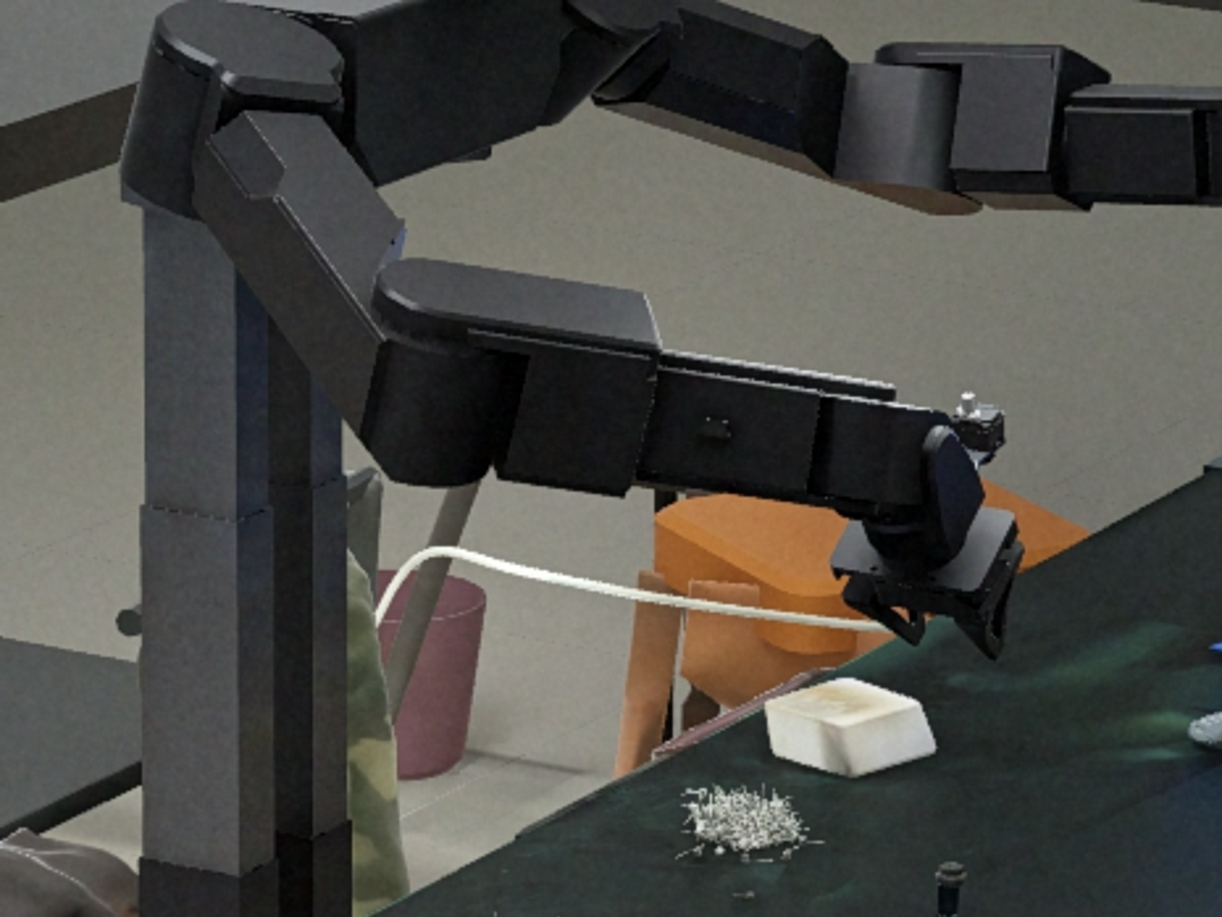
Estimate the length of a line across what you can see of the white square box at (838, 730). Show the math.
Real span ≈ 10.0 cm
Edges: (773, 750), (919, 706)
Span in pixels = √((919 - 773)² + (750 - 706)²) = 152 px
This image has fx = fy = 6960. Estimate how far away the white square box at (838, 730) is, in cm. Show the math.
Depth = focal length × real span / span in pixels = 6960 × 10.0 / 152 = 457.9 cm
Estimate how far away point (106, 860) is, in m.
5.11
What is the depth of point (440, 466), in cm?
401.5
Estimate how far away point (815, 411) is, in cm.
407.5
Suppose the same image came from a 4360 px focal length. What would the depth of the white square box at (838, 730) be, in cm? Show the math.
Depth = focal length × real span / span in pixels = 4360 × 10.0 / 152 = 286.8 cm
